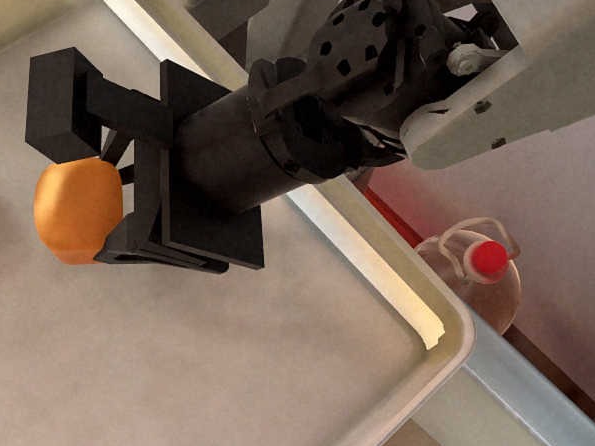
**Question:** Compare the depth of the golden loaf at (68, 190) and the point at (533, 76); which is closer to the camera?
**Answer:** the point at (533, 76)

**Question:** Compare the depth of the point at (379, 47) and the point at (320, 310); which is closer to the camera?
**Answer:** the point at (379, 47)

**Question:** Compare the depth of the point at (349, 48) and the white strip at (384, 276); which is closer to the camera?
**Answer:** the point at (349, 48)

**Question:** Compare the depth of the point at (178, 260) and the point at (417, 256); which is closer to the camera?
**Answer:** the point at (178, 260)

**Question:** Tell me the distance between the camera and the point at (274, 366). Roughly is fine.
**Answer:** About 49 cm from the camera.

